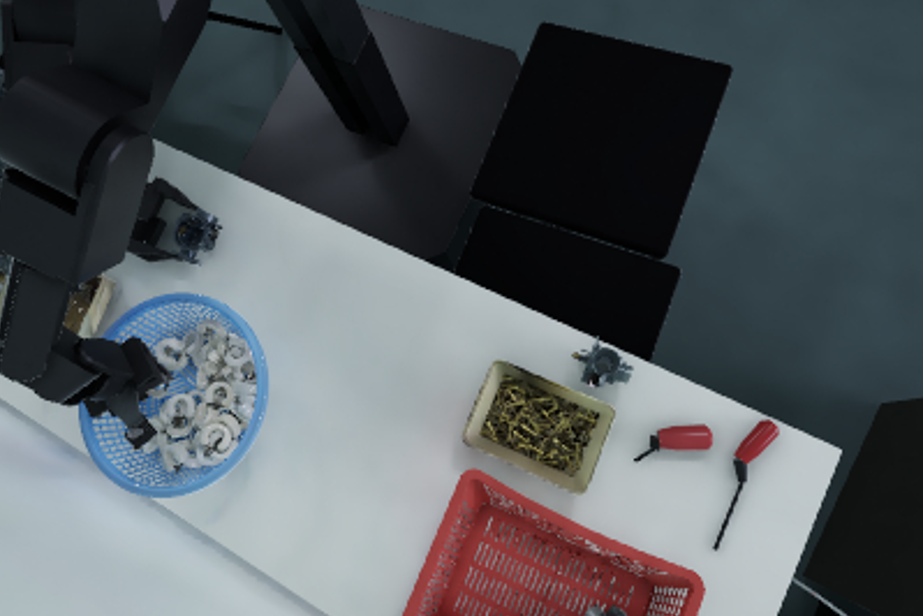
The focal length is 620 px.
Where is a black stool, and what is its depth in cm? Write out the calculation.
Pixel: (651, 123)
Endpoints: (506, 100), (698, 164)
Span in the image = √((698 - 506)² + (164 - 100)²) = 202 px
Real span ≈ 41.4 cm
Distance from the camera = focal length · real span / span in the image = 620 · 41.4 / 202 = 127.1 cm
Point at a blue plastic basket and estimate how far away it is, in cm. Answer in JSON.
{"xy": [116, 475], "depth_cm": 84.1}
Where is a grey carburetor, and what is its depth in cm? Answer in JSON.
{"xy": [591, 371], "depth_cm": 79.8}
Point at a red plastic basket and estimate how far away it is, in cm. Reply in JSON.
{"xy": [690, 605], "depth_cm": 70.2}
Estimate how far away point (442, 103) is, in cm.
155.0
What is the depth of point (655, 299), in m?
1.183
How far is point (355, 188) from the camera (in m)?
1.538
